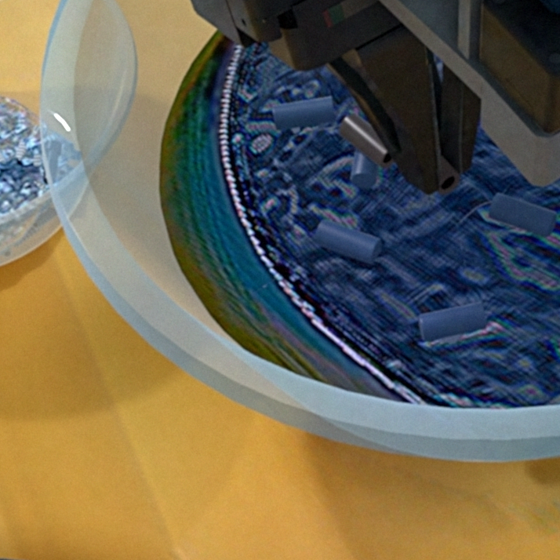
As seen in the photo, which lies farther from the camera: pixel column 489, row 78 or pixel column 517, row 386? Pixel column 517, row 386.
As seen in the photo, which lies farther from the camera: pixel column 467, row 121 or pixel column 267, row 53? Pixel column 267, row 53.
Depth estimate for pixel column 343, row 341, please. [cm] 57.1 centimetres.
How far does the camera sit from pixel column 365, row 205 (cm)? 58.7 centimetres.
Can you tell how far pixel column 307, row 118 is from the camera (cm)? 60.7 centimetres.
